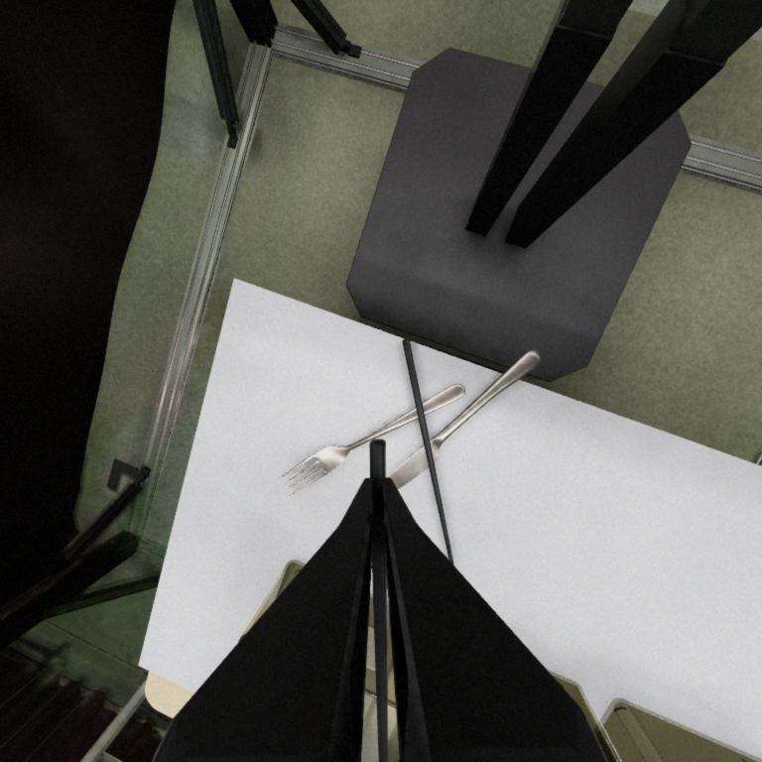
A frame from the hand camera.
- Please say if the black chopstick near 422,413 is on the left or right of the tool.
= right
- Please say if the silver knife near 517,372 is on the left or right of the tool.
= right
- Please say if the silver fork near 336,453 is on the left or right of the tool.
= left
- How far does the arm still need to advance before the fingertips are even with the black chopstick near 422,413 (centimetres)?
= 12
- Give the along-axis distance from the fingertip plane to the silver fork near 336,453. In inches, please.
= 5
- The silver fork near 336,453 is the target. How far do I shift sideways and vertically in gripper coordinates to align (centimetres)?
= 4 left, 8 down
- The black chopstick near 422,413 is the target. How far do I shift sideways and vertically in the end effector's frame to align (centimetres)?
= 4 right, 3 down
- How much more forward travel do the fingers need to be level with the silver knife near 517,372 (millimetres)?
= 121
